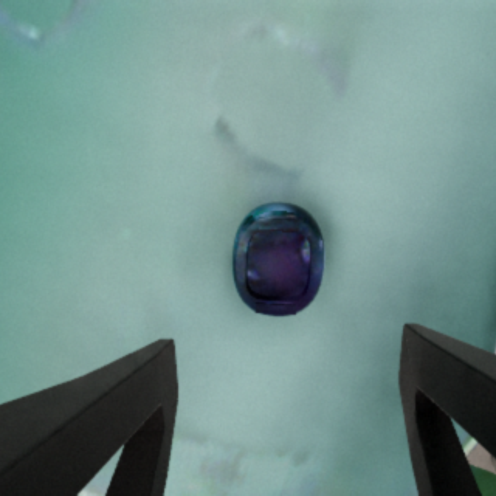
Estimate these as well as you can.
Prompt: How far across, left or right, is the spot at pixel 33,68 from the jaws? Measure in centimeters. Round it.
Response: left: 6 centimeters

Prompt: What's the approach distance from the fingertips to the spot at pixel 315,132? Measure in centimeters. Round it.
Response: 5 centimeters

Prompt: How far are the tips of the gripper jaws from the spot at pixel 323,65? Measure in centimeters. Round it.
Response: 7 centimeters

Prompt: sideways and vertical correction to aim the gripper at the spot at pixel 315,132? Measure in centimeters. Round it.
Response: right: 1 centimeter, then up: 4 centimeters

Prompt: Project the fingertip-to-spot at pixel 33,68 vector onto the approach axis: how long is it? Measure in centimeters. Round it.
Response: 5 centimeters

